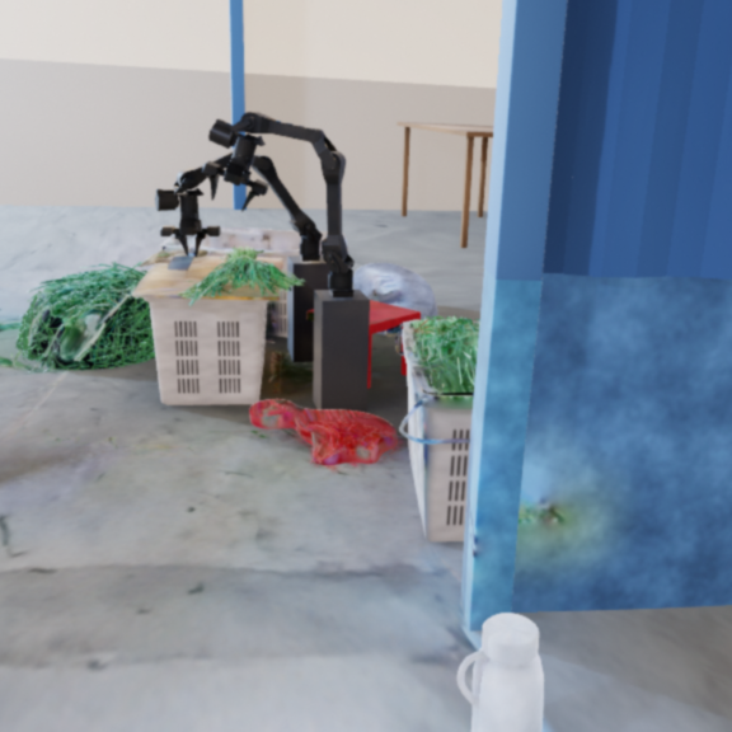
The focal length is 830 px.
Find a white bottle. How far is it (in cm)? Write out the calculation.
Pixel: (505, 624)
Opposite edges: (457, 672), (542, 672)
Size in the image = 542 − 457 = 85 px
Real size ≈ 11.6 cm
Distance from the camera = focal length × real size ÷ size in the image = 830 × 11.6 ÷ 85 = 113.3 cm
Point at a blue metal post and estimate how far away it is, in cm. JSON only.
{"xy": [529, 22], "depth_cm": 118.2}
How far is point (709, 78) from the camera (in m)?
1.297
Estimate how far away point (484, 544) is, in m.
1.435
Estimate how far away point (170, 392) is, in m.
2.511
